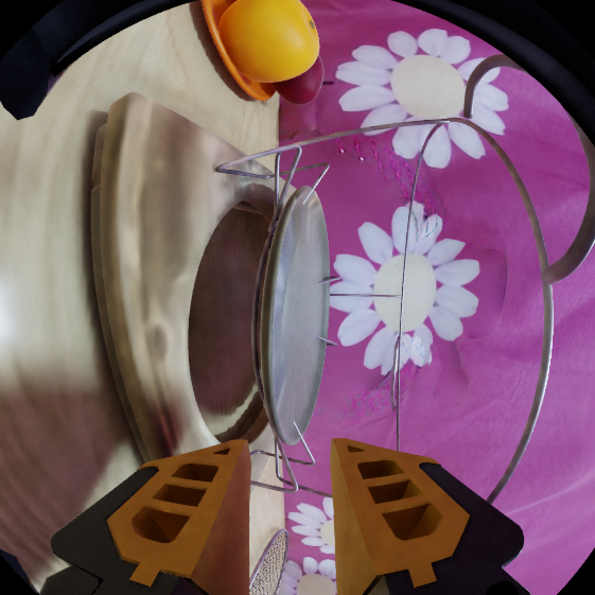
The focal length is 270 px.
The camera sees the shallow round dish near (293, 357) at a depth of 6.0 inches.
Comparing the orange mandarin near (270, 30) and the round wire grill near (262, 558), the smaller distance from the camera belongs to the orange mandarin.
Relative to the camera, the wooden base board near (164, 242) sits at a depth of 3.2 inches.
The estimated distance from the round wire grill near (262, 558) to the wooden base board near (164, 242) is 13.9 inches.
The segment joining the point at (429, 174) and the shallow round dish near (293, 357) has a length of 8.8 inches.
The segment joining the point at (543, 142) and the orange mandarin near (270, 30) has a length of 11.6 inches.
